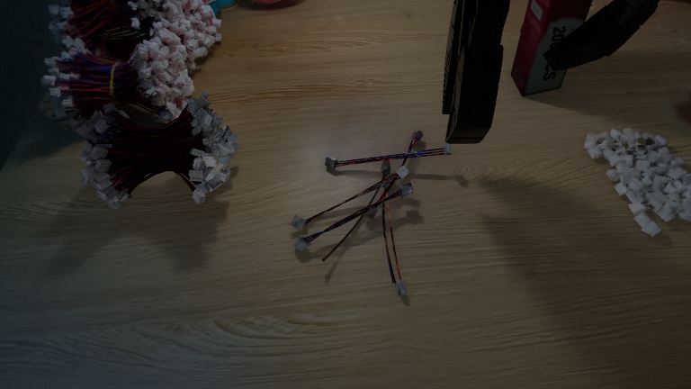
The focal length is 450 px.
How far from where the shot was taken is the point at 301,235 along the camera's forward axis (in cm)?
36.5

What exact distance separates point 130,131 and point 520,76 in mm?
382

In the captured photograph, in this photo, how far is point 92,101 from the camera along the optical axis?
45.3 centimetres

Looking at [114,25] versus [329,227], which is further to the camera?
[114,25]

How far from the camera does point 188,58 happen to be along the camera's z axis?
523 millimetres

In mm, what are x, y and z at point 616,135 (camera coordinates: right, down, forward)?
(250, -54, 418)

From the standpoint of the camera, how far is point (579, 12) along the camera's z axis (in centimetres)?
40.8

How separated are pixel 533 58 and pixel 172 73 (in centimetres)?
35.8

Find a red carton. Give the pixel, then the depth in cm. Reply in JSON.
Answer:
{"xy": [535, 77], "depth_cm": 45.5}

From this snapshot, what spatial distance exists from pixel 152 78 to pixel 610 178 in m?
0.425

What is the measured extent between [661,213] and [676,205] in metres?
0.014

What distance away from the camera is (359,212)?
1.231ft

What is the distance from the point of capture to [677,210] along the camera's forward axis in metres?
0.362

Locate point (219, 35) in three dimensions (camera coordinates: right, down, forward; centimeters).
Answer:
(-15.6, -19.6, 56.0)

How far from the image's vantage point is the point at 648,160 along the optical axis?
0.392 m

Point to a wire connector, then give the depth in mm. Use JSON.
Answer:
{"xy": [448, 148], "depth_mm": 396}

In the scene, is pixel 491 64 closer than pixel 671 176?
Yes

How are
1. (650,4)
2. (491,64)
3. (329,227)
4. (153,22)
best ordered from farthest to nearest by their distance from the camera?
1. (153,22)
2. (650,4)
3. (329,227)
4. (491,64)

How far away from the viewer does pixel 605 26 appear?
402 mm
